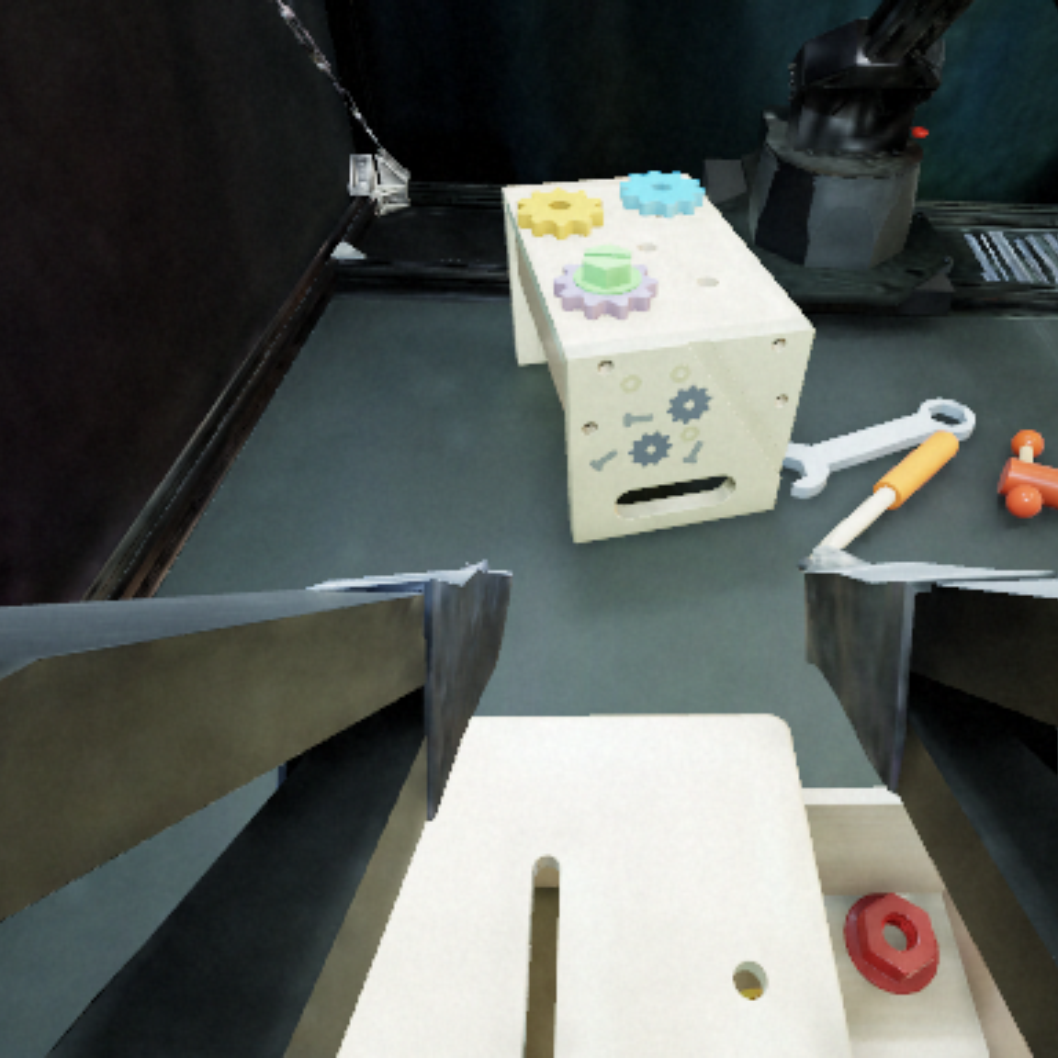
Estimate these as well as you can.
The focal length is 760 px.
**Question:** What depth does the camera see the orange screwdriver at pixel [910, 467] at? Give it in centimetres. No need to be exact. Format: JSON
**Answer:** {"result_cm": 47}

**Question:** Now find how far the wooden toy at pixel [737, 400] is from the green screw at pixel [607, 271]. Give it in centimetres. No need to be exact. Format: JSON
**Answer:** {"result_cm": 9}

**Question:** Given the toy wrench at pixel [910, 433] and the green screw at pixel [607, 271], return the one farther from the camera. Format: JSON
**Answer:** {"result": "toy wrench"}

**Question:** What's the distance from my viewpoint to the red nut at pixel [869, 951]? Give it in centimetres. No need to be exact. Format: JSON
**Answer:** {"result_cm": 27}

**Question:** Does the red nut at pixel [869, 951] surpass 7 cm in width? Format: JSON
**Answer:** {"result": false}

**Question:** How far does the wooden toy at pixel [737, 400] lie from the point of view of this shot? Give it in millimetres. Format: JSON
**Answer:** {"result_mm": 400}

